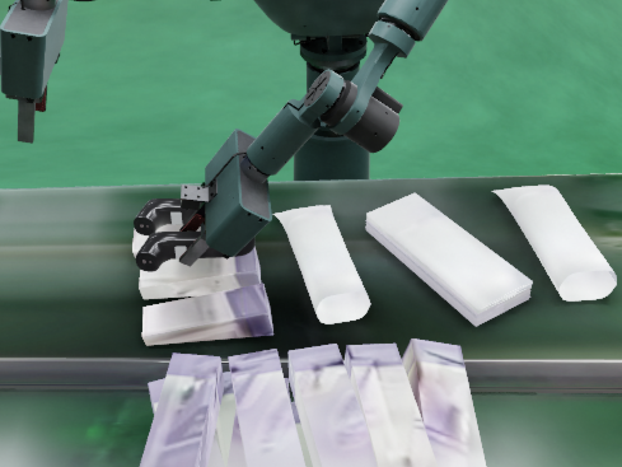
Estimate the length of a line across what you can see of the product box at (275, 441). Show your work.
True size ~ 5.0 cm
Endpoints: (243, 447), (298, 437)
Size in pixels = sqrt((298 - 243)**2 + (447 - 437)**2) = 56 px
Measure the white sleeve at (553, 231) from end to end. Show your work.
True size ~ 18.1 cm
Endpoints: (524, 187), (597, 299)
Size in pixels = sqrt((597 - 524)**2 + (299 - 187)**2) = 134 px
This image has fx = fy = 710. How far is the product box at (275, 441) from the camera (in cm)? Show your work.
Distance from the camera = focal length * true size / size in pixels = 710 * 5.0 / 56 = 63.4 cm
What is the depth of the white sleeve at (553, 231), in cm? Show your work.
Distance from the camera = focal length * true size / size in pixels = 710 * 18.1 / 134 = 95.9 cm
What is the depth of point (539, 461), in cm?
73.0
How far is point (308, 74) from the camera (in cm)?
135.9
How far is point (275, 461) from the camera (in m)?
0.612
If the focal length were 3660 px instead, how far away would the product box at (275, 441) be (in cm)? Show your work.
Distance from the camera = focal length * true size / size in pixels = 3660 * 5.0 / 56 = 326.8 cm
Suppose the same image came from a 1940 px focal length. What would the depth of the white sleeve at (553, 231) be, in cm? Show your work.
Distance from the camera = focal length * true size / size in pixels = 1940 * 18.1 / 134 = 262.0 cm
